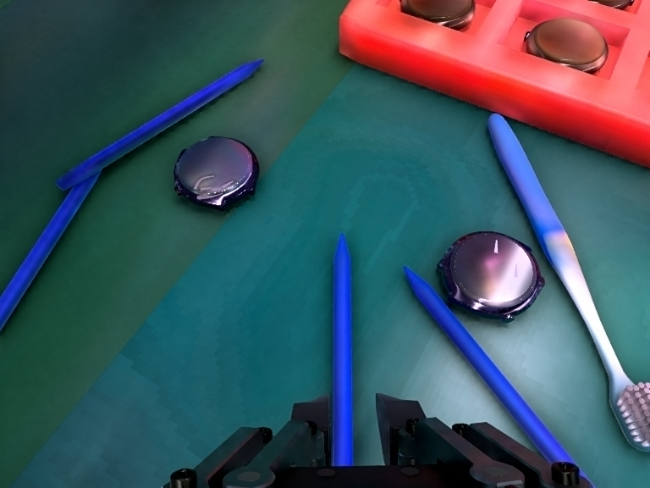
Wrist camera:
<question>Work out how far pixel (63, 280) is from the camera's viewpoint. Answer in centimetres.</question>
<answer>Roughly 28.5cm.</answer>
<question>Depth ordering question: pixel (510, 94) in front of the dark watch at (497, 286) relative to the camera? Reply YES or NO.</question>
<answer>NO</answer>
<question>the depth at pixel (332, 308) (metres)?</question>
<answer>Estimated at 0.274m.</answer>
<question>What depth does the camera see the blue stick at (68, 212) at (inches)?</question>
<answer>Depth: 11.7in.</answer>
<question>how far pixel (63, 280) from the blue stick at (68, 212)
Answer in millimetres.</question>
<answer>My estimate is 38mm.</answer>
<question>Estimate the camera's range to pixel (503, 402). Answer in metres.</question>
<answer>Roughly 0.243m from the viewpoint.</answer>
